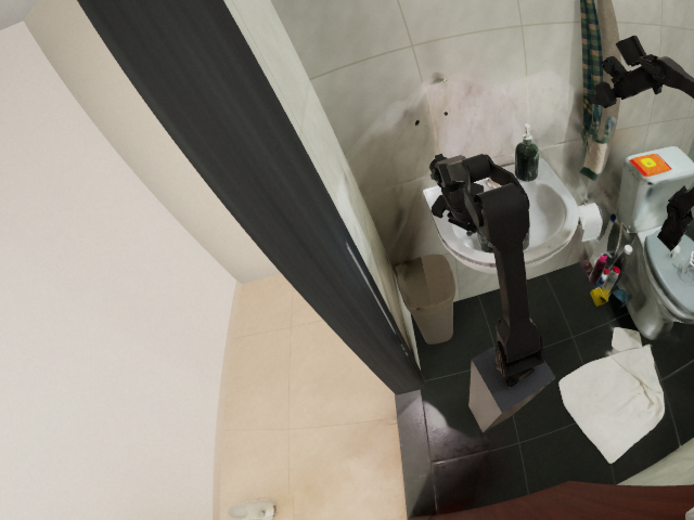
What's the spatial distance between the toilet at x=639, y=278 and the beige plastic waste bin at x=418, y=291?
=> I get 111.3 cm.
When you look at this photo, can you tell me which of the two, the toilet at x=639, y=278 or the orange wipes packet at x=655, y=164, is positioned farther away from the camera that took it?
=> The toilet, I'd say.
in the picture how much farther away the spot at pixel x=483, y=244 is than the spot at pixel x=528, y=359
=> Looks like 37.1 cm.
Ranking the green patterned hanging towel at x=589, y=38 and the beige plastic waste bin at x=418, y=291 by distance from the camera, which comes out farther?
=> The more distant is the beige plastic waste bin.
I'm checking: the spot at pixel x=541, y=375 further than 30 cm from the camera? Return a boolean.
=> true
